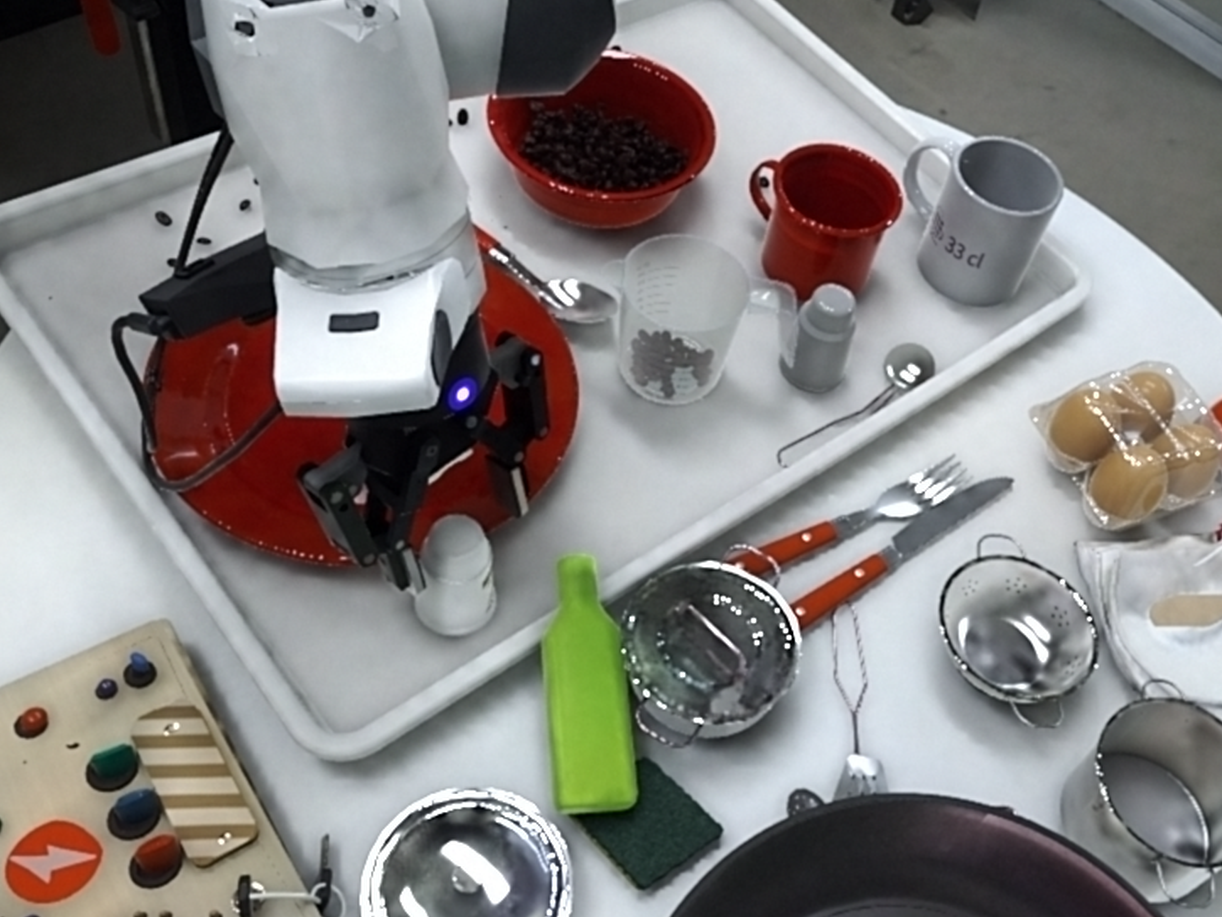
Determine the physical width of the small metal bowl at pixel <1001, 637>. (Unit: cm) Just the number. 9.8
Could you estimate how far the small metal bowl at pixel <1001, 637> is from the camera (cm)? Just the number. 82.6
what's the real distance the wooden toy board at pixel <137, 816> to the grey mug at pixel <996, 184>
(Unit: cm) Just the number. 70.0
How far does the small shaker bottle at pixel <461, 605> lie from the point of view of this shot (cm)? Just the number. 74.4
